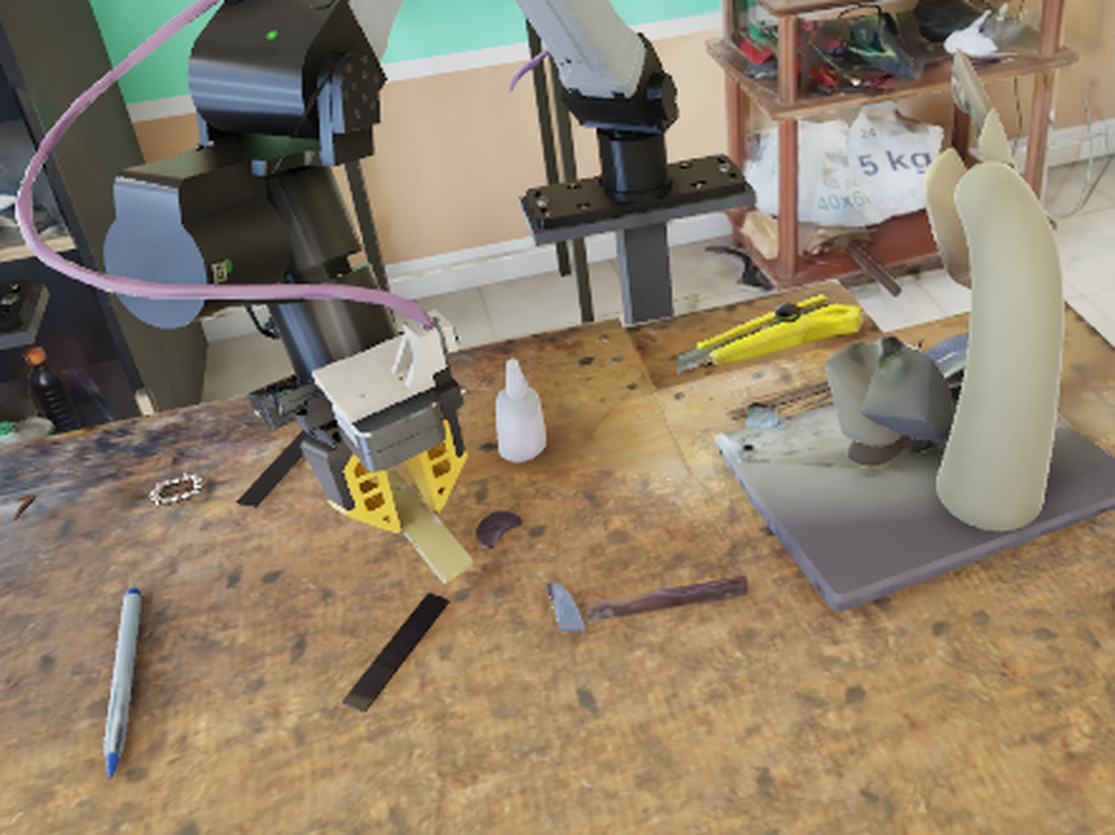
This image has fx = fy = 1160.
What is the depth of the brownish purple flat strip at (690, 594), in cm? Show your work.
Physical size ≈ 9.1 cm
Endpoints: (586, 612), (747, 585)
Size in pixels = sqrt((747 - 586)^2 + (612 - 585)^2) = 163 px
Distance from the camera = focal length * physical size / size in pixels = 1160 * 9.1 / 163 = 64.8 cm
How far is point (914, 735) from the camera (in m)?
0.573
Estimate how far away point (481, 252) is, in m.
2.576
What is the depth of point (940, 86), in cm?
224.6
